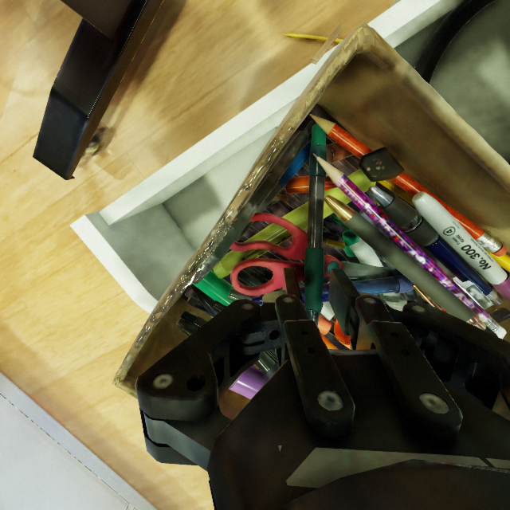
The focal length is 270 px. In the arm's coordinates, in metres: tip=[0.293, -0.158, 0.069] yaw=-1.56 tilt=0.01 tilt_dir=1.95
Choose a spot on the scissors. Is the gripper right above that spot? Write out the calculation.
Scissors: at (300, 241)
Spot straight below the gripper: (309, 279)
Offset right in the picture ≈ -0.006 m
Offset up in the picture ≈ 0.024 m
Picture right, in the arm's axes = (cos(yaw), sin(yaw)) = (cos(-1.56), sin(-1.56)) = (0.011, -1.000)
Picture up, in the arm's axes = (-sin(yaw), cos(yaw)) = (1.000, 0.011)
Move = offset right × picture right + offset up × picture up = -0.006 × (0.011, -1.000) + 0.024 × (1.000, 0.011) = (0.024, 0.006) m
New position = tip + move = (0.293, -0.158) + (0.024, 0.006) = (0.317, -0.152) m
Length of the move = √(0.024² + 0.006²) = 0.025 m
Lined up (within 0.02 m)? 0.025 ≥ 0.02, so no
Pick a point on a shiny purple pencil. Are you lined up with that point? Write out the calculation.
Shiny purple pencil: at (404, 240)
Spot straight below the gripper: (309, 279)
Offset right in the picture ≈ 0.055 m
Offset up in the picture ≈ 0.025 m
Picture right, in the arm's axes = (cos(yaw), sin(yaw)) = (cos(-1.56), sin(-1.56)) = (0.011, -1.000)
Picture up, in the arm's axes = (-sin(yaw), cos(yaw)) = (1.000, 0.011)
Move = offset right × picture right + offset up × picture up = 0.055 × (0.011, -1.000) + 0.025 × (1.000, 0.011) = (0.026, -0.055) m
New position = tip + move = (0.293, -0.158) + (0.026, -0.055) = (0.319, -0.213) m
Length of the move = √(0.026² + (-0.055)²) = 0.061 m
Lined up (within 0.02 m)? 0.061 ≥ 0.02, so no
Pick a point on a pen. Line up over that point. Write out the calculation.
Pen: at (316, 226)
Spot straight below the gripper: (309, 279)
Offset right in the picture ≈ 0.002 m
Offset up in the picture ≈ 0.034 m
Picture right, in the arm's axes = (cos(yaw), sin(yaw)) = (cos(-1.56), sin(-1.56)) = (0.011, -1.000)
Picture up, in the arm's axes = (-sin(yaw), cos(yaw)) = (1.000, 0.011)
Move = offset right × picture right + offset up × picture up = 0.002 × (0.011, -1.000) + 0.034 × (1.000, 0.011) = (0.034, -0.002) m
New position = tip + move = (0.293, -0.158) + (0.034, -0.002) = (0.327, -0.160) m
Length of the move = √(0.034² + (-0.002)²) = 0.034 m
Lined up before the move (within 0.02 m)? 0.034 ≥ 0.02, so no
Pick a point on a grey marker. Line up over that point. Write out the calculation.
Grey marker: at (476, 255)
Spot straight below the gripper: (309, 279)
Offset right in the picture ≈ 0.101 m
Offset up in the picture ≈ 0.016 m
Picture right, in the arm's axes = (cos(yaw), sin(yaw)) = (cos(-1.56), sin(-1.56)) = (0.011, -1.000)
Picture up, in the arm's axes = (-sin(yaw), cos(yaw)) = (1.000, 0.011)
Move = offset right × picture right + offset up × picture up = 0.101 × (0.011, -1.000) + 0.016 × (1.000, 0.011) = (0.017, -0.101) m
New position = tip + move = (0.293, -0.158) + (0.017, -0.101) = (0.310, -0.259) m
Length of the move = √(0.017² + (-0.101)²) = 0.102 m
Lined up before the move (within 0.02 m)? 0.102 ≥ 0.02, so no
